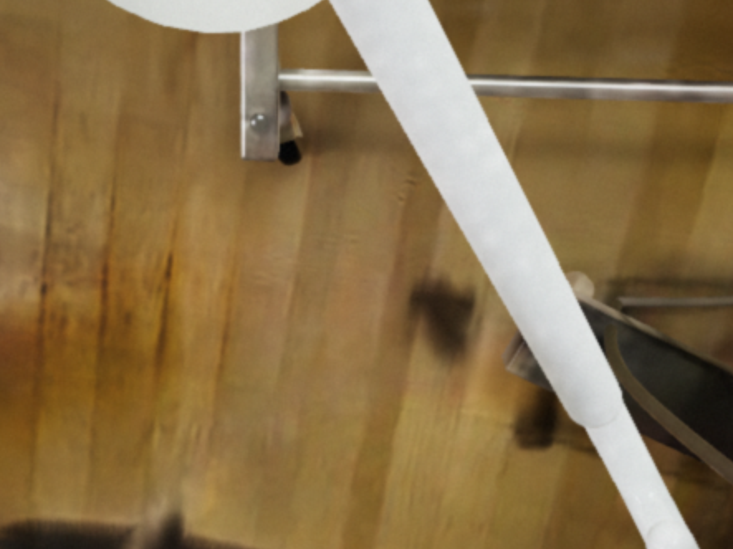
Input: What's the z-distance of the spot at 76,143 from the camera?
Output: Estimated at 84.8 cm.
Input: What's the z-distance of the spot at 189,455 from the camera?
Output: Estimated at 94.4 cm.
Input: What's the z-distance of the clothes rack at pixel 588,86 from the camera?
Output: Estimated at 72.5 cm.
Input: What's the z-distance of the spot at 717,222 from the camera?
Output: Estimated at 88.1 cm.
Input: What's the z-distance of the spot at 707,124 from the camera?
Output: Estimated at 85.4 cm.
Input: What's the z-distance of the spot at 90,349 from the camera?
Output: Estimated at 90.8 cm.
